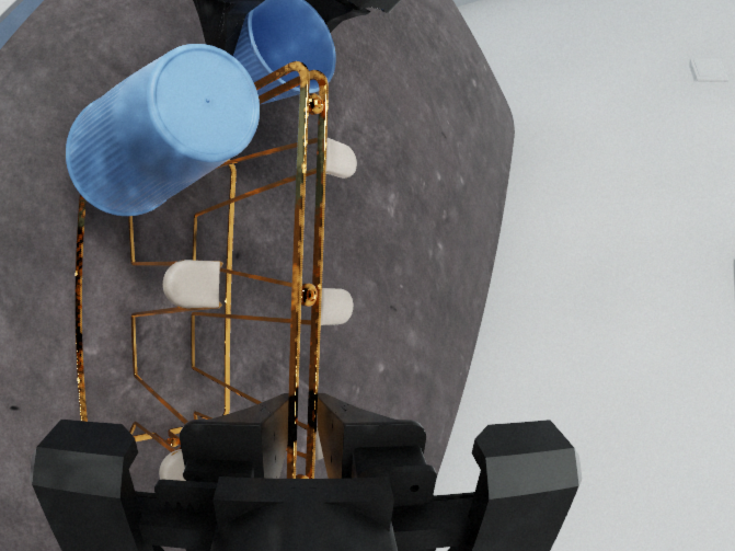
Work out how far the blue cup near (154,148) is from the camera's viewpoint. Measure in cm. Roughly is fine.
Its depth is about 16 cm.

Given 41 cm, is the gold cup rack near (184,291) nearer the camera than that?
Yes.

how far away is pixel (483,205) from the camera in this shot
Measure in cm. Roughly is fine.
That's 80 cm.

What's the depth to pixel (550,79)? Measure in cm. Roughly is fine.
Somewhere near 101 cm.

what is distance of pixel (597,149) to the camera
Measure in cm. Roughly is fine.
The depth is 84 cm.

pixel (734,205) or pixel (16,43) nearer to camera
Looks like pixel (16,43).

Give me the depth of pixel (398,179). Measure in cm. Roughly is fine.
It's 56 cm away.

